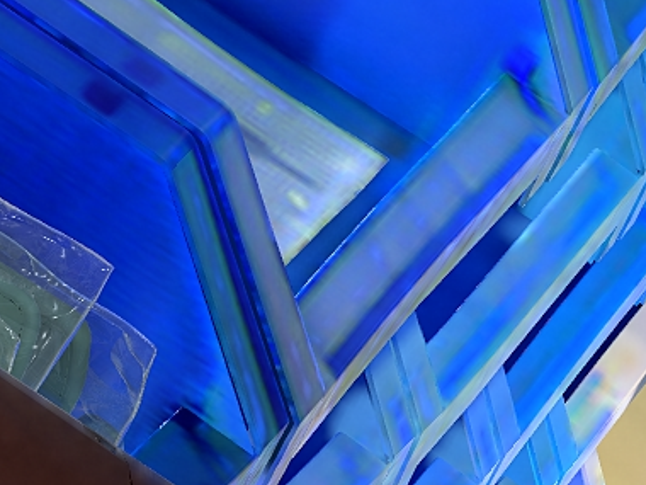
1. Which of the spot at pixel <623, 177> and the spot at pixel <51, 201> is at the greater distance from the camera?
Farther: the spot at pixel <623, 177>
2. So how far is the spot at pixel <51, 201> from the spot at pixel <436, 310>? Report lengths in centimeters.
Approximately 25.6 centimeters.
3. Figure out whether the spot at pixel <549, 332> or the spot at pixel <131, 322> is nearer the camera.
The spot at pixel <131, 322> is nearer.
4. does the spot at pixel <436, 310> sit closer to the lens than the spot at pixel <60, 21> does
No
